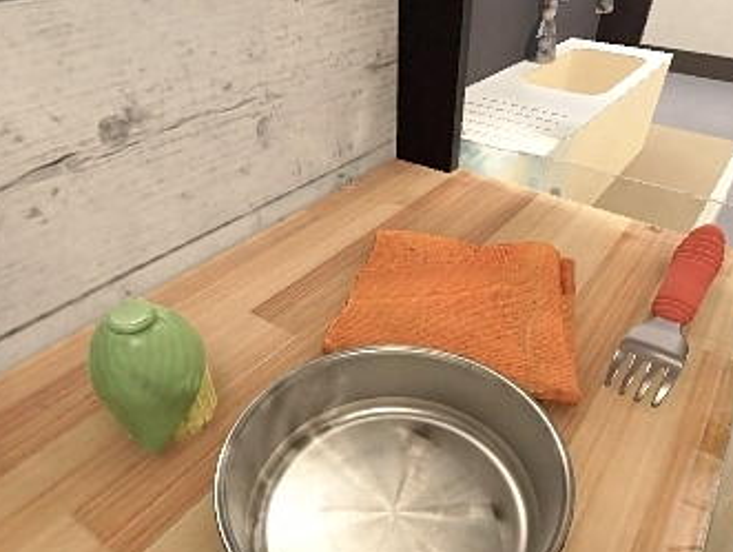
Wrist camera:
Looking through the camera, the fork @ [672, 349] is about 19.7 cm away.
From where the picture was taken, the silver metal pot @ [359, 506] is about 15.6 cm away.
The depth of point [563, 329] is 21.5 cm.
Of point [674, 353] and point [295, 380], the shallower in depth is point [295, 380].
The range from the camera to point [672, 369] is 18.9 cm.
Point [499, 346] sits 20.6 cm from the camera.
Relative to the camera, point [176, 329] sits at a depth of 16.9 cm.
